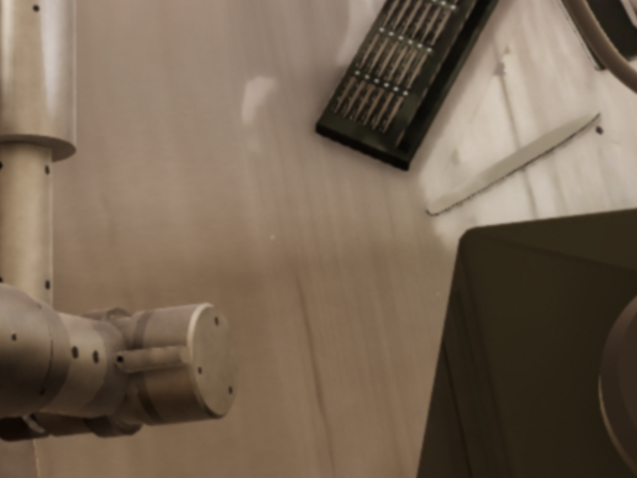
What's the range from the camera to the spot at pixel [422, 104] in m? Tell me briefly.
1.82 metres or so.

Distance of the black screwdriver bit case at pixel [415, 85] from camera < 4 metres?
Yes

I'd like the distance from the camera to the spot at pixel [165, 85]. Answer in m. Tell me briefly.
Looks like 1.83 metres.

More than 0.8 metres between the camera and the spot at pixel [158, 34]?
Yes

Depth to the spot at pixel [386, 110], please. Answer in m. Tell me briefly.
Depth: 1.81 metres.

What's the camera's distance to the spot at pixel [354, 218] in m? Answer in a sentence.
I'd say 1.79 metres.

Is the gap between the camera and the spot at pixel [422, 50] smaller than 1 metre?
No

